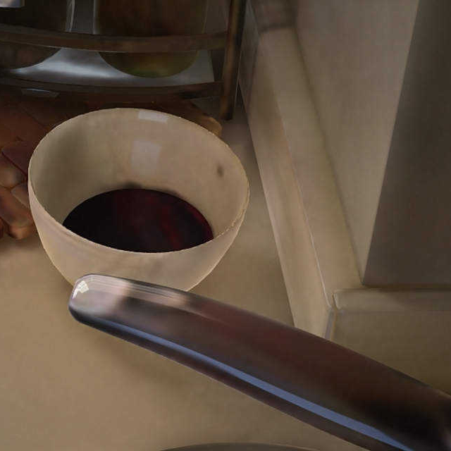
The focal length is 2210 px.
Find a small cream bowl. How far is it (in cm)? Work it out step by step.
Position in the image: (105, 207)
Edge pixels: (29, 193), (247, 204)
Size in the image = sqrt((247 - 29)**2 + (204 - 193)**2) = 218 px
Physical size ~ 9.4 cm
Distance from the camera = focal length * physical size / size in the image = 2210 * 9.4 / 218 = 95.3 cm
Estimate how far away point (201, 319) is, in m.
0.638
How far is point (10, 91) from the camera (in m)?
1.047
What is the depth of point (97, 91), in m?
1.047
